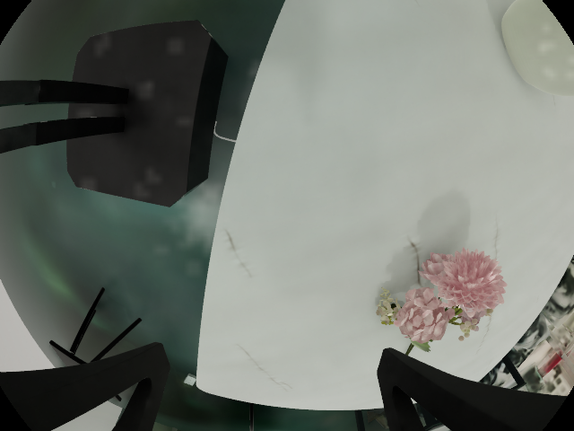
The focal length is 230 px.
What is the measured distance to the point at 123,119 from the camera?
22.30 inches

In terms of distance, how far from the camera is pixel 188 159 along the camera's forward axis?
2.070 feet

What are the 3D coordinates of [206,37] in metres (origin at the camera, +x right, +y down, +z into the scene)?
(-0.232, -0.515, 0.497)

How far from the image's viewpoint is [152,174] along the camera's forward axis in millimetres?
645

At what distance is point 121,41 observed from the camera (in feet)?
1.55

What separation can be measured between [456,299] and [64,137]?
0.74m

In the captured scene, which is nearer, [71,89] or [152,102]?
[71,89]

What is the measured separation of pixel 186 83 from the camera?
54.8 cm

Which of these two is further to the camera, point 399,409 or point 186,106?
point 186,106

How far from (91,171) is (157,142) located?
337mm

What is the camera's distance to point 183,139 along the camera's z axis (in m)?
0.61

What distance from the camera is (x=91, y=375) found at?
0.104 ft

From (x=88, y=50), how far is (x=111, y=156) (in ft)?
1.49

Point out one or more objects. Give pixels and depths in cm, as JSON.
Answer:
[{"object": "pink artificial flower bouquet", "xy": [477, 282], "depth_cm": 13.0}]

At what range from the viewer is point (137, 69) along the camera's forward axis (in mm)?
518

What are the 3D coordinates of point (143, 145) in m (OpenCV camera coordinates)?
(-0.458, -0.224, 0.609)

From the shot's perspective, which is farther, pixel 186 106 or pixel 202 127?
pixel 202 127

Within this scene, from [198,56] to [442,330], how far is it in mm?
775
